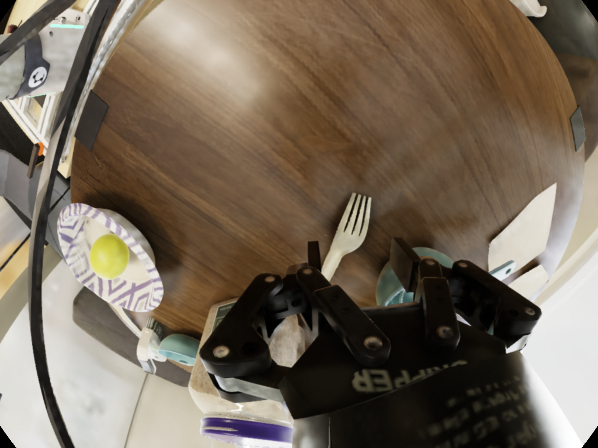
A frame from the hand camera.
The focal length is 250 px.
what is distance between the paper napkin at (527, 237) and the purple lid at (257, 430)
[inches]

14.6

Estimate depth: the teal measuring cup at (171, 349). [inches]

10.9

Give me the difference in range between the scrubbing brush at (150, 332) and the point at (142, 292), the first being farther. [inches]

1.6

What distance is the purple lid at (257, 430) from the camera at? [inches]

5.9

